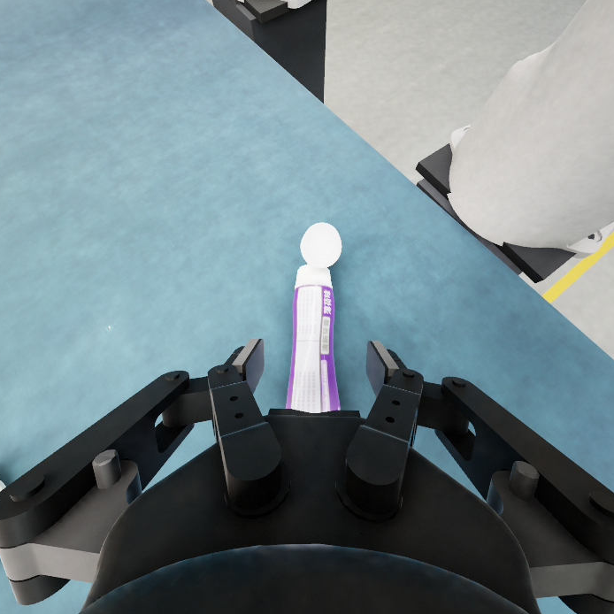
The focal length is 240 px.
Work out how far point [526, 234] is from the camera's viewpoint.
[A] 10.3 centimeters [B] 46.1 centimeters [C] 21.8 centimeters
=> [C] 21.8 centimeters
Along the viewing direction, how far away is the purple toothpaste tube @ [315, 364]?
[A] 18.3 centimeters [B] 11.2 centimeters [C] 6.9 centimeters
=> [A] 18.3 centimeters
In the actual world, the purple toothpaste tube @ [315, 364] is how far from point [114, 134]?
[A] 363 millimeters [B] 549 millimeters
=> [A] 363 millimeters
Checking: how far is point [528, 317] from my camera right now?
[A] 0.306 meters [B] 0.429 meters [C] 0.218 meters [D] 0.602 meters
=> [C] 0.218 meters
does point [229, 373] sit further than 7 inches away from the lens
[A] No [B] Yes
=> [A] No
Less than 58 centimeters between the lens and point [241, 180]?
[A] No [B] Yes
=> [B] Yes
